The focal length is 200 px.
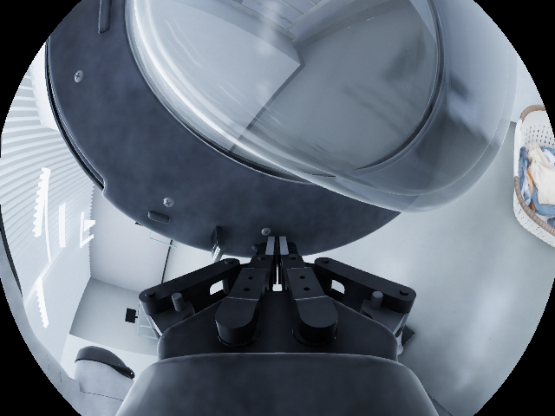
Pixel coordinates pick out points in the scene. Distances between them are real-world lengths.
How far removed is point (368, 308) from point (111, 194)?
0.523ft

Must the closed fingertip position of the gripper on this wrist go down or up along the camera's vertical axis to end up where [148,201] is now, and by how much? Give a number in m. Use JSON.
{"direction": "up", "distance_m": 0.038}

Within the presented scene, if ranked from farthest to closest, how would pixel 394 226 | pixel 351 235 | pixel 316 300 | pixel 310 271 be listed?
pixel 394 226, pixel 351 235, pixel 310 271, pixel 316 300

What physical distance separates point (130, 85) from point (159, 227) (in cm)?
9.5

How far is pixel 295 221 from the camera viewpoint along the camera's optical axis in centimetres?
15.8

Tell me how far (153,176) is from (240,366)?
116 millimetres

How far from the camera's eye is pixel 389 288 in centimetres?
7.4

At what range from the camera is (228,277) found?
10.1cm

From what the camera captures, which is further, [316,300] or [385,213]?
[385,213]

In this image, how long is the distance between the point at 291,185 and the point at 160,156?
0.292ft

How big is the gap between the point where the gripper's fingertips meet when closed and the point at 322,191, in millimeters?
58

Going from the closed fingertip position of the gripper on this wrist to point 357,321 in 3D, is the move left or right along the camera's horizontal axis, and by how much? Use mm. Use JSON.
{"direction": "right", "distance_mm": 29}

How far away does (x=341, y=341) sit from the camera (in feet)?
0.17

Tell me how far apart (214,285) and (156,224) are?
1.52 meters

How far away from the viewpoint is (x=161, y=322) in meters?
0.06

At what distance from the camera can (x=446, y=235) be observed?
0.34 metres

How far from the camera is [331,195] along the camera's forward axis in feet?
0.51

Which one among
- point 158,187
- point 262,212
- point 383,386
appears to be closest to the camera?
point 383,386

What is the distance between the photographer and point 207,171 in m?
0.11

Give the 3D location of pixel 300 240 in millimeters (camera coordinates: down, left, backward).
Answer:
(29, -20, -171)

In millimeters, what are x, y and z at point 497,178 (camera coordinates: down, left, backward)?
(-69, -510, -245)

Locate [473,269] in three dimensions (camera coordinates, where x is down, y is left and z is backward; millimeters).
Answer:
(133, -428, -261)

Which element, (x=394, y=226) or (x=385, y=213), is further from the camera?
(x=394, y=226)

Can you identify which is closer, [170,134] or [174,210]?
[170,134]

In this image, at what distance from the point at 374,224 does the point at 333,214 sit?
0.07m

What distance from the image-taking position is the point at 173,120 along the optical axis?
0.09 m

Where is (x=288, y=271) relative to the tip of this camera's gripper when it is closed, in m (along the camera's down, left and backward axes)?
(-0.004, -0.005, 0.064)
